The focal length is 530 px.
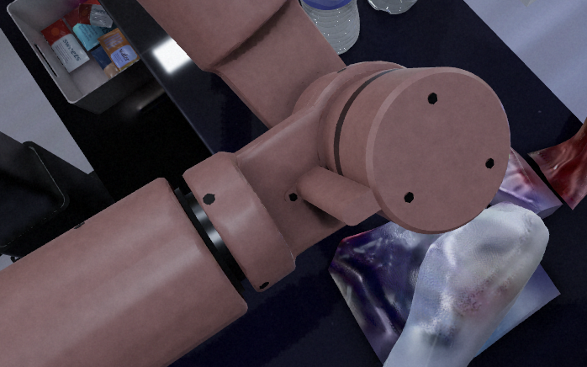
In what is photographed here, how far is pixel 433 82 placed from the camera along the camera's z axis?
193 mm

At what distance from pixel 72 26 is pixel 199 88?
0.63 meters

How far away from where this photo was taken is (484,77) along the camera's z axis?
1.754 ft

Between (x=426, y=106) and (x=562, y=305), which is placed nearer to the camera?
(x=426, y=106)

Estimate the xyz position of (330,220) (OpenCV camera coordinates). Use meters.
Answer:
(0.018, 0.018, 0.253)

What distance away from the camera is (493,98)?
202mm

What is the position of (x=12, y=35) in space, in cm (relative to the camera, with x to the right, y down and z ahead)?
(-55.7, -29.3, 109.1)

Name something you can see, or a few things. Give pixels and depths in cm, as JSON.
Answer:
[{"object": "red white packet", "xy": [73, 49], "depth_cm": 104.4}, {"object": "white bag", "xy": [446, 291], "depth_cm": 41.8}, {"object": "red food packet", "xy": [574, 174], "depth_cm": 45.1}]

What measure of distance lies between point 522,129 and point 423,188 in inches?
14.45

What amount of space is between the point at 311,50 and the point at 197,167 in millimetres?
101

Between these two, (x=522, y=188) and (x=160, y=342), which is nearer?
(x=160, y=342)

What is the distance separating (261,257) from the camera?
0.721 feet

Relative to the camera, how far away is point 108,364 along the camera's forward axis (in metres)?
0.20

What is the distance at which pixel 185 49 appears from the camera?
27.6 cm

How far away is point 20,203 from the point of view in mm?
785

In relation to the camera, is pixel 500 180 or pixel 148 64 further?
pixel 148 64

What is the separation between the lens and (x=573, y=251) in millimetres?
478

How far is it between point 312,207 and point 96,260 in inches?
3.77
